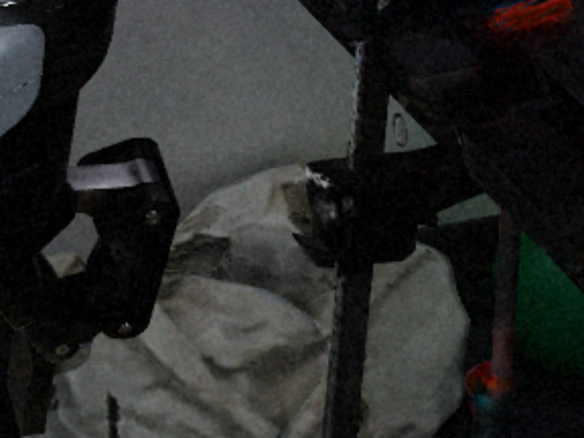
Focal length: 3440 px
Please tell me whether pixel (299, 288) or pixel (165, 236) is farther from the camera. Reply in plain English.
It would be pixel (299, 288).
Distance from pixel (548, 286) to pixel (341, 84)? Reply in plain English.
It comes to 0.8ft.
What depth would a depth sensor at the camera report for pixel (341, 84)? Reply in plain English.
9.3ft.
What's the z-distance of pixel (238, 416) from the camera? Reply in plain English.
About 8.9ft from the camera.
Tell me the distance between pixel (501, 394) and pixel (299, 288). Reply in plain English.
I'd say 4.4ft.
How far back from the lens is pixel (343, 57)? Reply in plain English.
The camera is 9.3ft from pixel (343, 57).
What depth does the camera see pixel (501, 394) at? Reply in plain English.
Approximately 4.8ft.
